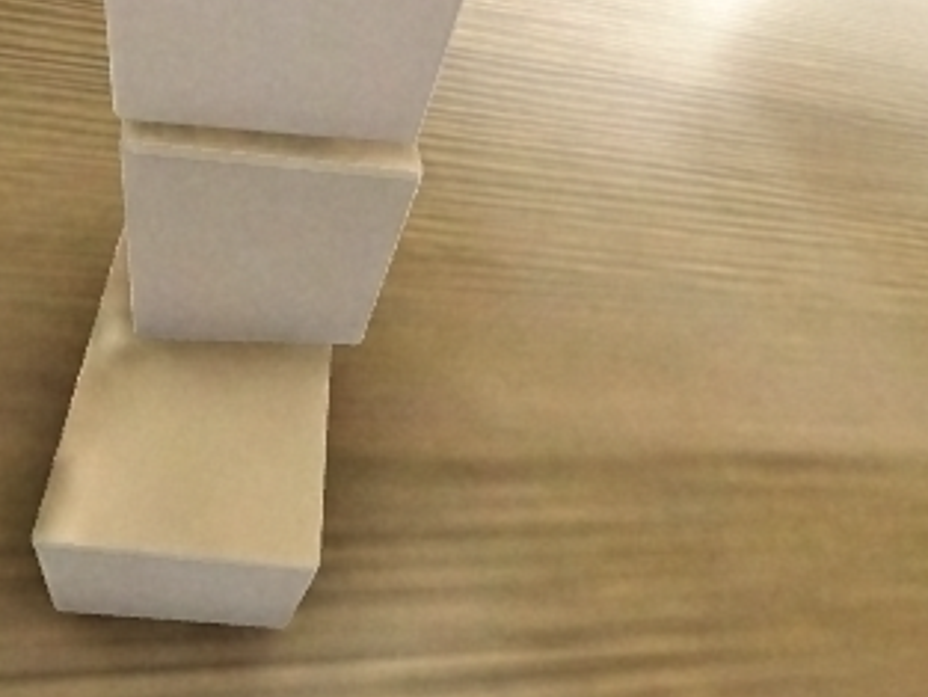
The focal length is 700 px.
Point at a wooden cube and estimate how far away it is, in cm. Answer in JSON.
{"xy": [206, 217], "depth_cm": 7.0}
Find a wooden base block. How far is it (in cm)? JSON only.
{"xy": [146, 446], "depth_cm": 7.8}
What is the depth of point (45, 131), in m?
0.14
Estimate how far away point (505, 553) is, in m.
0.11
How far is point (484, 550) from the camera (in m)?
0.11
